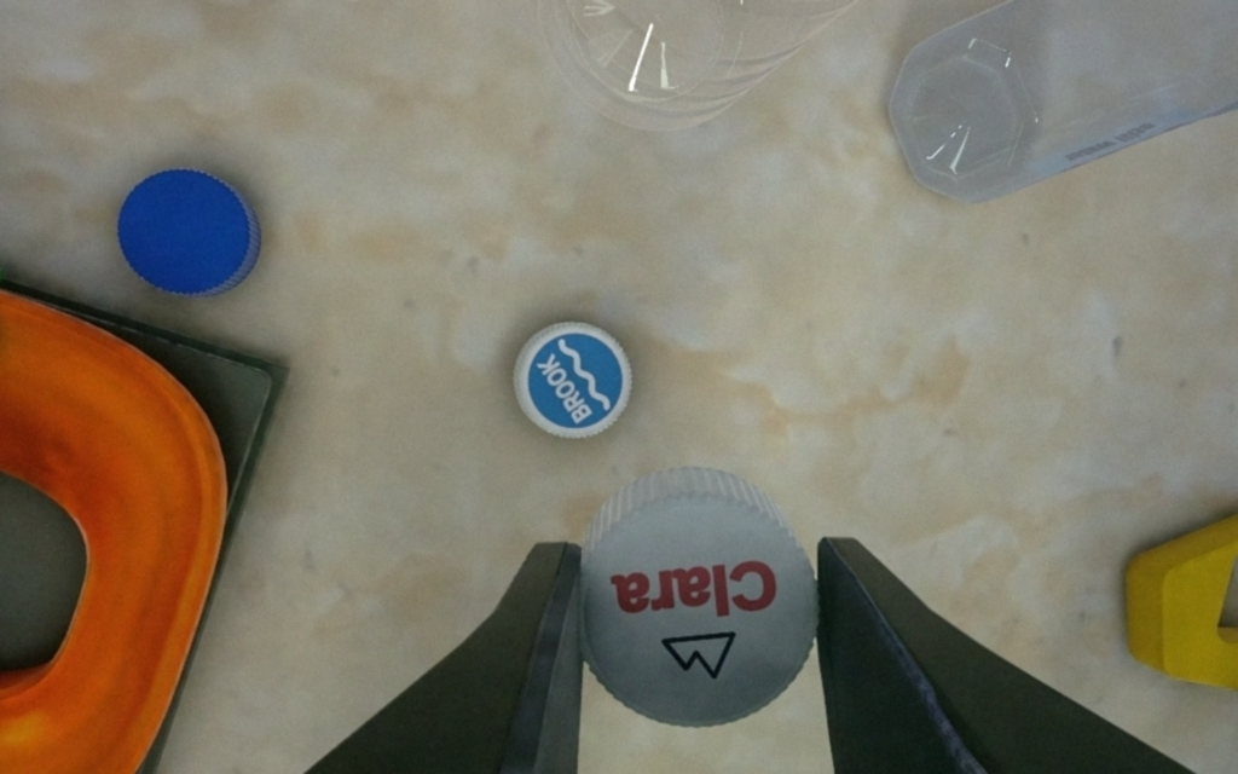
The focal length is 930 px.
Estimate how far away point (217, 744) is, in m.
0.241
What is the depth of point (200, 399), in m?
0.225
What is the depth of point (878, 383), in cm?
26.8
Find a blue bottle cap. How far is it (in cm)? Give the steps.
Pixel: (173, 207)
Edge pixels: (166, 291), (212, 175)
Apparent span = sqrt((212 - 166)^2 + (291 - 175)^2) = 125 px
Actual span ≈ 3.0 cm
Distance = focal length * actual span / apparent span = 930 * 3.0 / 125 = 22.3 cm
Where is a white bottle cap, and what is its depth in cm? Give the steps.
Pixel: (674, 640)
Edge pixels: (700, 466), (700, 727)
Apparent span = 727 - 466 = 261 px
Actual span ≈ 3.2 cm
Distance = focal length * actual span / apparent span = 930 * 3.2 / 261 = 11.4 cm
